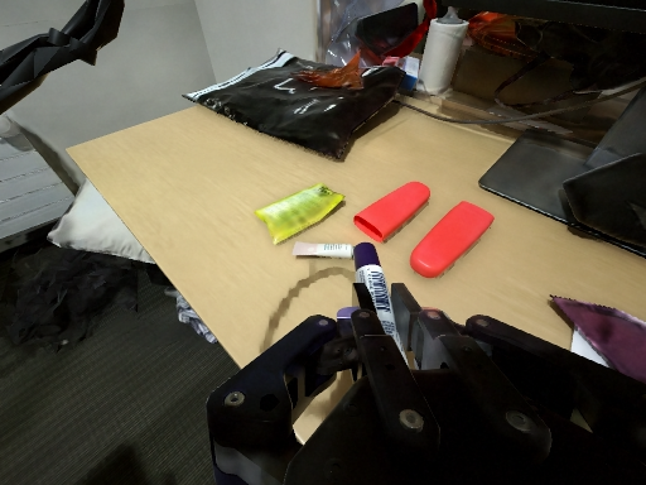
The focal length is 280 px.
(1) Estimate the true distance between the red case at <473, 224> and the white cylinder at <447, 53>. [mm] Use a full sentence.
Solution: The distance of the red case at <473, 224> from the white cylinder at <447, 53> is about 375mm.
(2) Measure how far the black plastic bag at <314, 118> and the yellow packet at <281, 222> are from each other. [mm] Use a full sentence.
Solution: The segment joining the black plastic bag at <314, 118> and the yellow packet at <281, 222> has a length of 224mm.
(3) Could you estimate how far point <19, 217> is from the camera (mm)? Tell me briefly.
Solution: Measured from the camera, point <19, 217> is 1168mm away.
